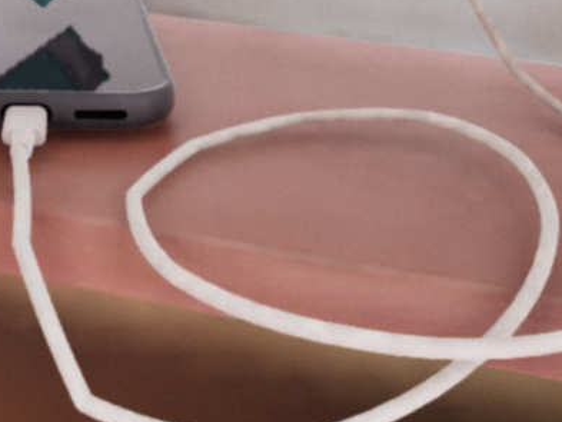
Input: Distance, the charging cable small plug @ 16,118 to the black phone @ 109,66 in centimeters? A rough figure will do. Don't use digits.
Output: five centimetres
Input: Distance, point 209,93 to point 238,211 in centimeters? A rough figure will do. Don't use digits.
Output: ten centimetres
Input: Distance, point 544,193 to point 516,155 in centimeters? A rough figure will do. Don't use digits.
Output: two centimetres
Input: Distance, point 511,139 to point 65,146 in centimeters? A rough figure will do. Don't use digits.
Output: thirteen centimetres
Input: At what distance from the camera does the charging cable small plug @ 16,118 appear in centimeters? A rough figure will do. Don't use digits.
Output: twenty-one centimetres
